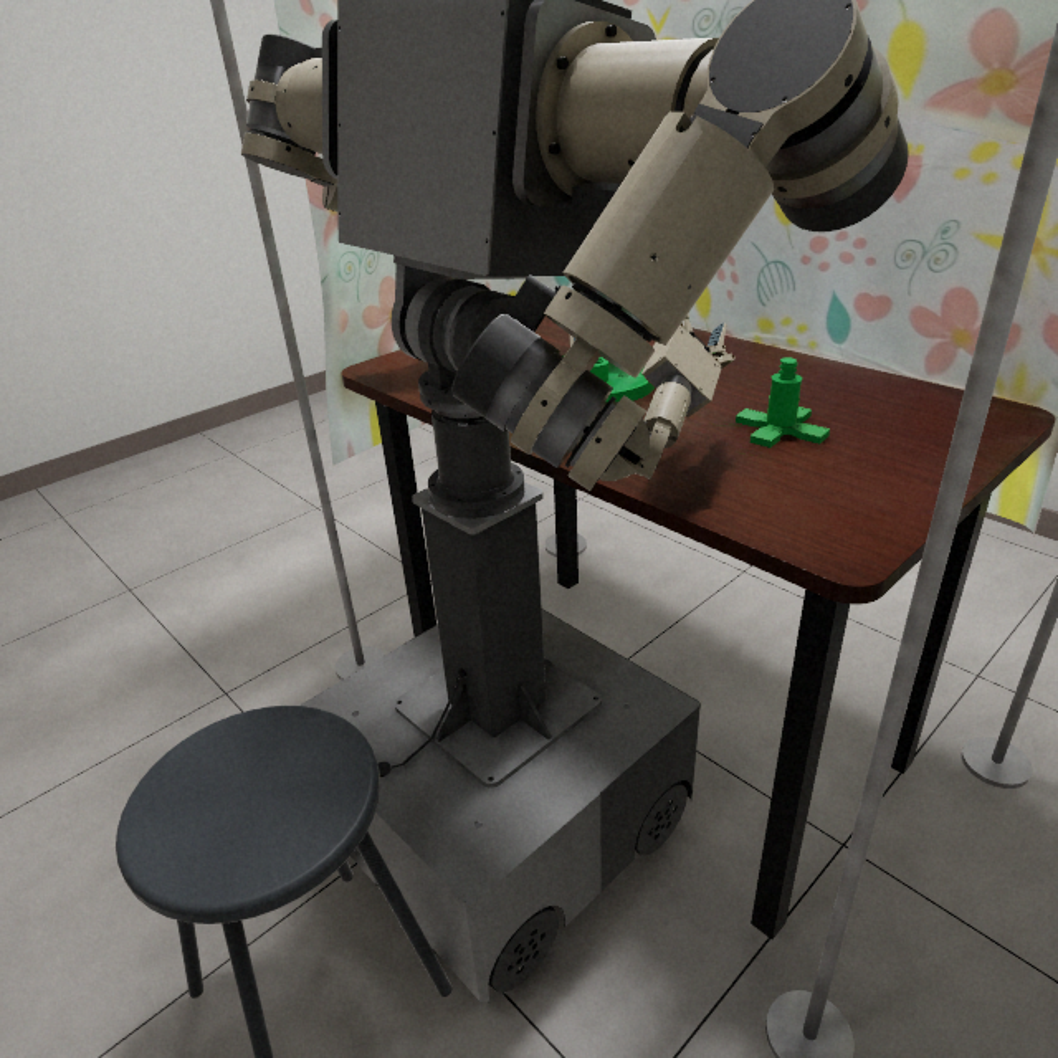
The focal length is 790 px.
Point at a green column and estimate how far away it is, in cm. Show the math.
Position in the image: (779, 407)
Edges: (780, 426), (789, 357)
Apparent size = sqrt((789 - 780)^2 + (426 - 357)^2) = 70 px
Real size: about 9.9 cm
Depth = focal length * real size / apparent size = 790 * 9.9 / 70 = 111.7 cm
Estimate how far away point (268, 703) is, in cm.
179.2
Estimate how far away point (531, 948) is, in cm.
119.0
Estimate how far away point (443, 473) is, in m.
1.064
